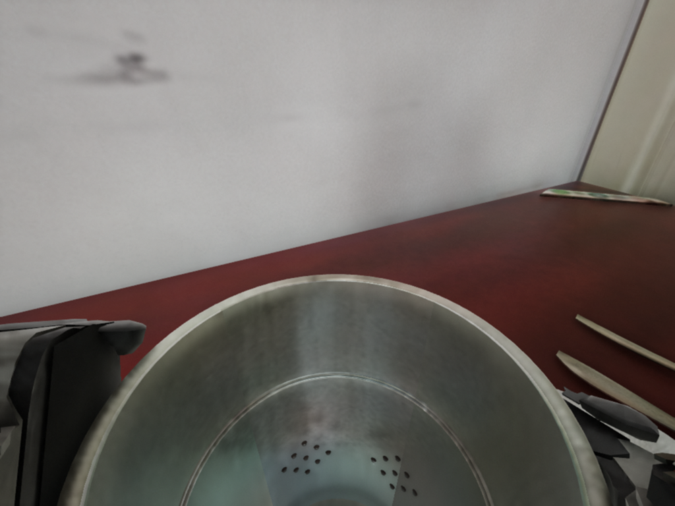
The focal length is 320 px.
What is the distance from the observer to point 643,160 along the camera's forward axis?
511 millimetres

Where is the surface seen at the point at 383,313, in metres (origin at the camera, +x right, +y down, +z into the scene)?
(0.014, 0.018, 0.095)

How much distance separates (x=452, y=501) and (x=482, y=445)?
32 millimetres

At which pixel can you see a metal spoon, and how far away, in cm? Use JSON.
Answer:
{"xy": [585, 370], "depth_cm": 20.8}

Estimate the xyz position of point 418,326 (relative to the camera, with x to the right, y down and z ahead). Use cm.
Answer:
(2.3, 2.1, 9.1)

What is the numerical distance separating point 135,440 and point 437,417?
7.9cm

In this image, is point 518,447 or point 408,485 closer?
point 518,447

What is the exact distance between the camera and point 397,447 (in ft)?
0.39

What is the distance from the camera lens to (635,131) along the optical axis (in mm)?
511

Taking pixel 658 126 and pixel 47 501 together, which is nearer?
pixel 47 501

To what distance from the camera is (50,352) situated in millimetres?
50

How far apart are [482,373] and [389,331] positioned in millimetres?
28

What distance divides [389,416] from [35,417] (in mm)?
98

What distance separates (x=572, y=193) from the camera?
510 mm

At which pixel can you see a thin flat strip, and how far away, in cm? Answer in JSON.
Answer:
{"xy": [629, 200], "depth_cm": 48.1}

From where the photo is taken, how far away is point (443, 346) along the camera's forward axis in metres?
0.09

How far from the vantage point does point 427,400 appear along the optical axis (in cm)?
9.9

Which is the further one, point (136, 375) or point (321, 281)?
point (321, 281)

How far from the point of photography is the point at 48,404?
0.162 feet
